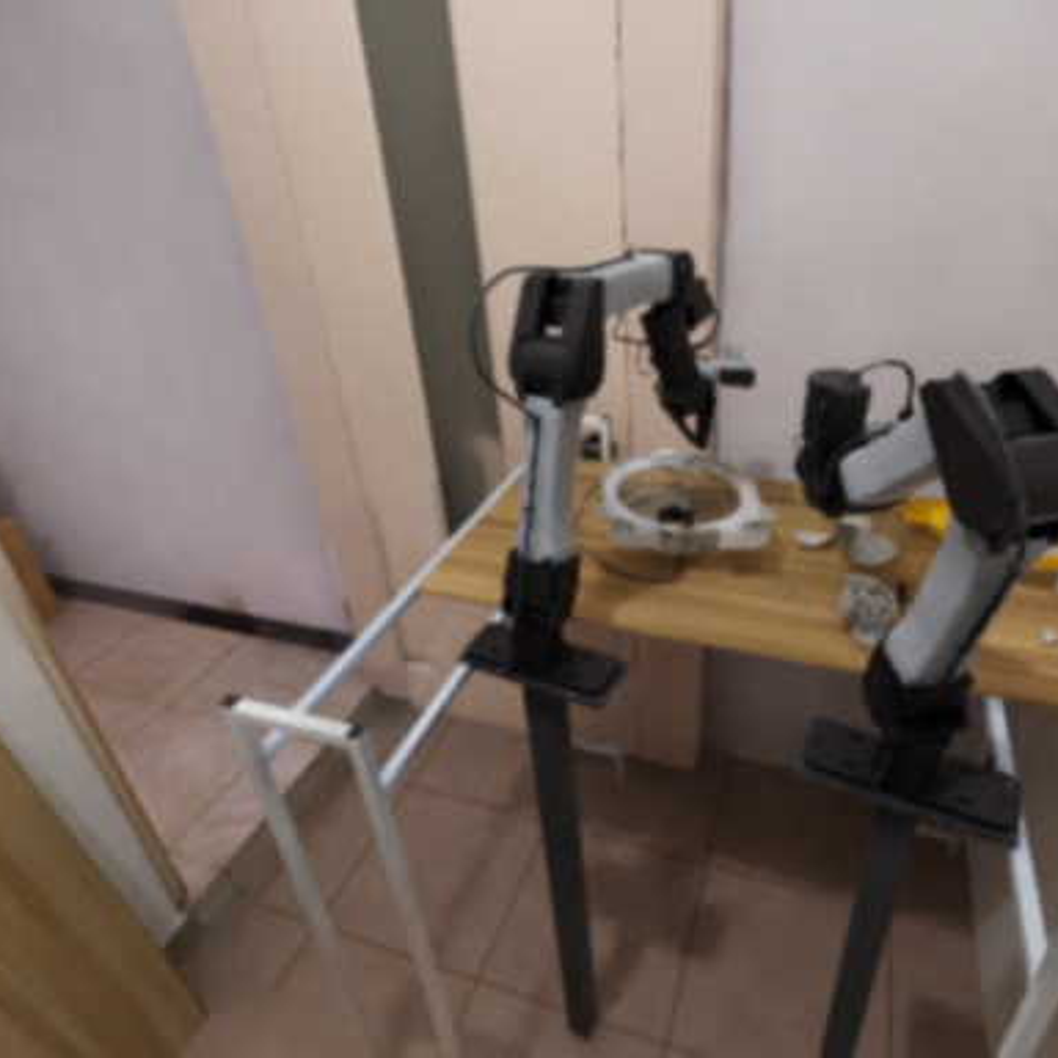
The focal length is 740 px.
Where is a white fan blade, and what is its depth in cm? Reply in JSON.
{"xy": [872, 544], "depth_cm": 112.6}
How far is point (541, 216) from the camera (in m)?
1.336
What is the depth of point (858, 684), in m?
1.725
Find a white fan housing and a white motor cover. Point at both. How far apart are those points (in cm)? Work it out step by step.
White fan housing: pixel (731, 535), depth ~ 103.9 cm
White motor cover: pixel (866, 590), depth ~ 99.5 cm
Gap in the image plane ~ 18.9 cm
Depth gap = 103.9 - 99.5 = 4.4 cm
Total distance = sqrt(gap in the image plane**2 + depth gap**2) = sqrt(18.9**2 + 4.4**2) = 19.4 cm
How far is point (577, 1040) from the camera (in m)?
1.407
